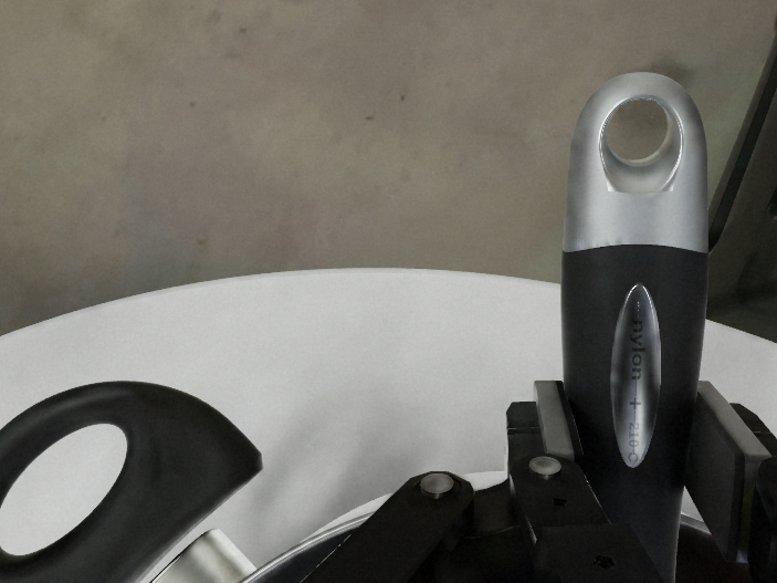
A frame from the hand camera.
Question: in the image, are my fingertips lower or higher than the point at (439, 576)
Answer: higher

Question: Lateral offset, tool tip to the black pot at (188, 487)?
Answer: 10.7cm to the left

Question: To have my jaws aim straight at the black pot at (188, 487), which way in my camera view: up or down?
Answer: down

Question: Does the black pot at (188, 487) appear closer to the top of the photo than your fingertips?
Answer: no

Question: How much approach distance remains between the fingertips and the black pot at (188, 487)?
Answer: 0.8cm

